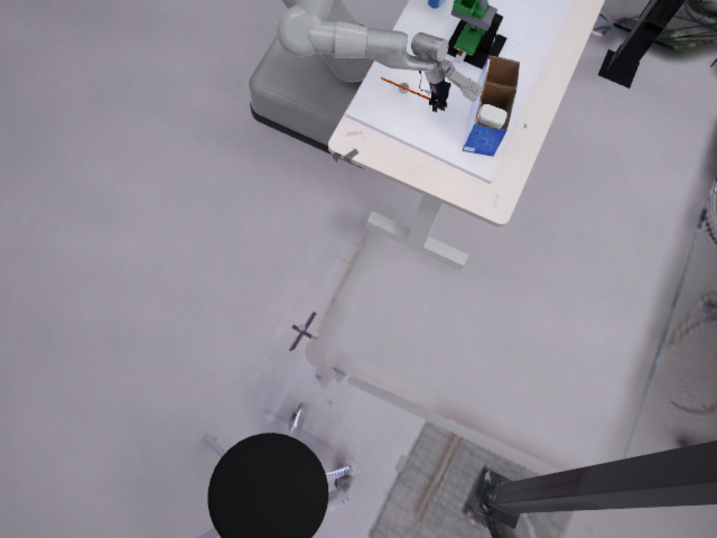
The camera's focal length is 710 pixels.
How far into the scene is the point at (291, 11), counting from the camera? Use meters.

1.83 meters

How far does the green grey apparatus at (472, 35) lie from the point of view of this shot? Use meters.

2.28 meters

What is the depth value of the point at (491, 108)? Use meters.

2.04 meters

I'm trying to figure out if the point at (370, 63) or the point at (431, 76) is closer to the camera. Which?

The point at (431, 76)

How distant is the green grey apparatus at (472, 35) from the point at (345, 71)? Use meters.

0.53 meters

